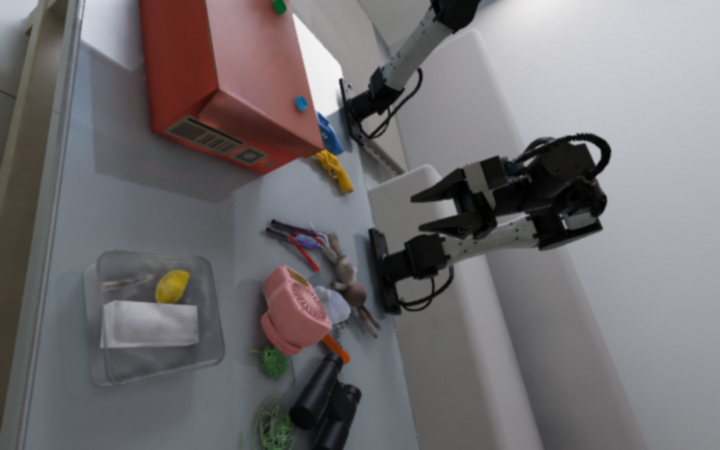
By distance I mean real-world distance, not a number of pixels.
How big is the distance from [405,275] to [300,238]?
0.288 m

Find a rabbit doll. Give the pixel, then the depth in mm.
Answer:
[352,289], 744 mm

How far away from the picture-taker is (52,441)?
304 millimetres

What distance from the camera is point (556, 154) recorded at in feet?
1.692

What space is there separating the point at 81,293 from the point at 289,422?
0.955 ft

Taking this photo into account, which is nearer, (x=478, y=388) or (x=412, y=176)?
(x=478, y=388)

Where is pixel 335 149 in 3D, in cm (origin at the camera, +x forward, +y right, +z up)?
(92.0, -5.7, 17.4)

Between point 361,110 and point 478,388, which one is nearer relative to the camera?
point 361,110

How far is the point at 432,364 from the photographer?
5.416ft

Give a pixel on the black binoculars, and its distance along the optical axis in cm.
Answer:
[323,385], 55.7 cm

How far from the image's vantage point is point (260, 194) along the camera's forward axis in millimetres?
639

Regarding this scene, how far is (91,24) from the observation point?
46.8 centimetres

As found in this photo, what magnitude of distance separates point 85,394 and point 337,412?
12.86 inches

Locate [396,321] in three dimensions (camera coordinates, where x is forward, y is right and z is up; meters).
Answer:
(1.796, 0.162, -0.431)

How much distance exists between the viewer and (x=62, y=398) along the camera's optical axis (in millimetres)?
318

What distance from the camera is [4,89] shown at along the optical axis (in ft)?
2.476

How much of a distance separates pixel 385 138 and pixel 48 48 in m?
1.817

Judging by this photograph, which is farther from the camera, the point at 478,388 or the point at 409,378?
the point at 409,378

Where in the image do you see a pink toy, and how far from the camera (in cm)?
(289, 320), 49.0 cm

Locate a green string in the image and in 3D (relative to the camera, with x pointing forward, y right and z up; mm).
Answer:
[275, 364], at (523, -111, -182)

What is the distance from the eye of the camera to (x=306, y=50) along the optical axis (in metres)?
1.018
